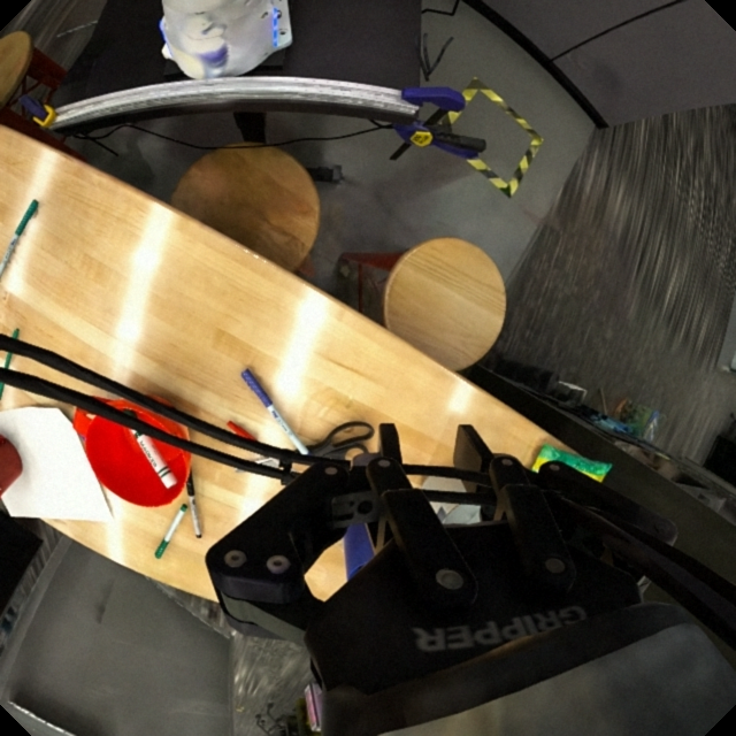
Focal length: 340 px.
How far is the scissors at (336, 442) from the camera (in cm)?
45.0
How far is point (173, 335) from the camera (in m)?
0.372
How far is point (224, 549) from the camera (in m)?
0.068
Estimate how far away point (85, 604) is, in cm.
80.9
